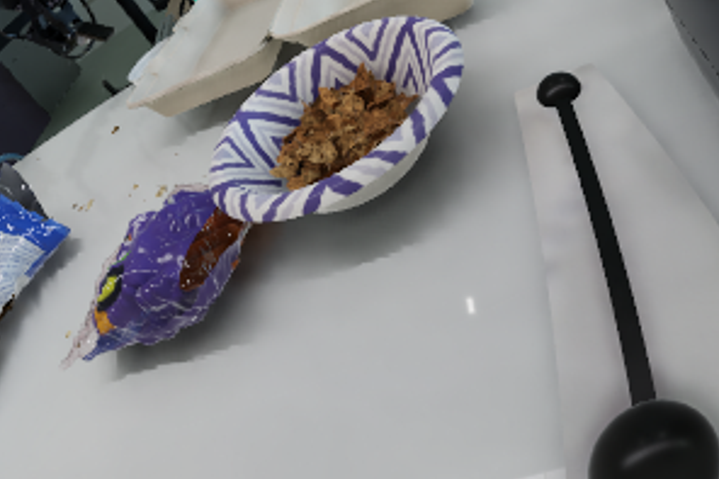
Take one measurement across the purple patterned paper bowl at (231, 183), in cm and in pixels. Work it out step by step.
Actual size ≈ 13.5 cm
Opposite edges: (216, 201), (461, 48)
Apparent size = √((461 − 216)² + (201 − 48)²) = 289 px
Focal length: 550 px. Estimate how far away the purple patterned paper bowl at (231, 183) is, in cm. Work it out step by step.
Distance = focal length × actual size ÷ apparent size = 550 × 13.5 ÷ 289 = 25.7 cm
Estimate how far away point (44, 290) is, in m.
0.389
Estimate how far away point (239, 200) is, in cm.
24.8
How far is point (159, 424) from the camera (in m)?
0.227
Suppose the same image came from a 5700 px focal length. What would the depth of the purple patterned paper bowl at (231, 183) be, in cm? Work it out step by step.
Distance = focal length × actual size ÷ apparent size = 5700 × 13.5 ÷ 289 = 266.3 cm
